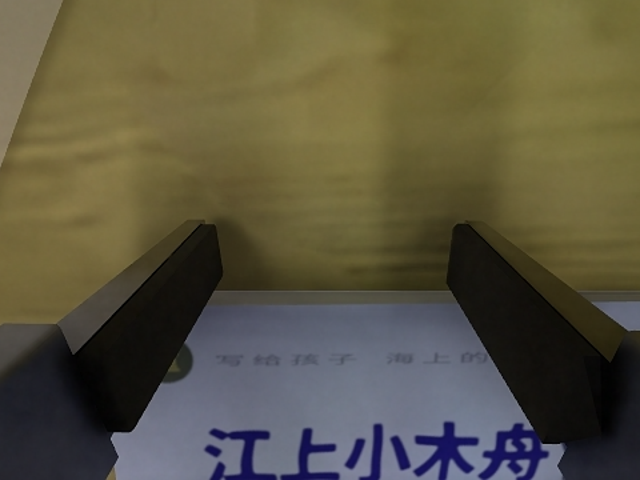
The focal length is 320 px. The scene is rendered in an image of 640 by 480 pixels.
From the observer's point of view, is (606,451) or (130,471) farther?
(130,471)

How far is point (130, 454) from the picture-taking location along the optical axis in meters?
0.086

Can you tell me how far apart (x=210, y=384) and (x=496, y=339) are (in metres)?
0.068

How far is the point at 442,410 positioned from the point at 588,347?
0.057m

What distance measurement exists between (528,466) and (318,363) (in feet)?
0.216

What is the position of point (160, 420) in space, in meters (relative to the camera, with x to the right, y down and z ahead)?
(-0.042, 0.048, 0.084)

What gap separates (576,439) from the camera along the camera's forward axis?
0.039 metres

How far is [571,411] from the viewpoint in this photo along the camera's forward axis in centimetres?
3.9

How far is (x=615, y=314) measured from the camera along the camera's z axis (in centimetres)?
7.9

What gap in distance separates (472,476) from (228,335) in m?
0.078

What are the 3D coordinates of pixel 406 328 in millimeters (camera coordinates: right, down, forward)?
(22, 23, 80)

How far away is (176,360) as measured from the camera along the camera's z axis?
0.081 metres

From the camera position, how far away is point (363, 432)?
0.279 feet

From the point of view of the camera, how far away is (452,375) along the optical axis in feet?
0.270

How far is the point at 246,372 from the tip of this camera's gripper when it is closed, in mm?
39

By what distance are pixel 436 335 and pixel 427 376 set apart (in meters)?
0.012

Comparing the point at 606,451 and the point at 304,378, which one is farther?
the point at 304,378

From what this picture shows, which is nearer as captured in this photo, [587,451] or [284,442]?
[587,451]

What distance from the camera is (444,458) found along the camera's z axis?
87 mm

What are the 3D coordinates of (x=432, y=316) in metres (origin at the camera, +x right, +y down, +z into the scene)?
(0.028, 0.019, 0.079)

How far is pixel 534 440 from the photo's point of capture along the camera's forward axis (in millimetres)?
86

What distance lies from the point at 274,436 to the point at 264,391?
14 millimetres

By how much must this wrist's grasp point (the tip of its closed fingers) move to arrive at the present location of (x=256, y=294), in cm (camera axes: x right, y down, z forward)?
(-2.1, 1.2, 0.9)

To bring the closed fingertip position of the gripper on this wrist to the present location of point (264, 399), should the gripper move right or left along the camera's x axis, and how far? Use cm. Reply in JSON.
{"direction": "left", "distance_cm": 1.8}
